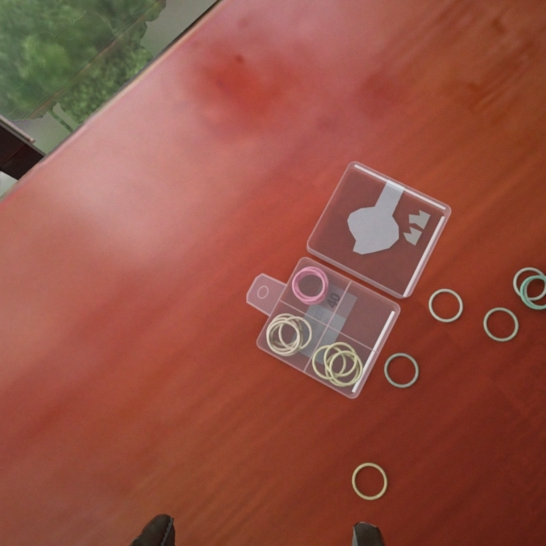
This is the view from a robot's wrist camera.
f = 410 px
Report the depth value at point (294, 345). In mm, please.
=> 246 mm
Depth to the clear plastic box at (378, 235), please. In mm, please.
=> 257 mm
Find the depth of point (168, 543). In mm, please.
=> 82 mm
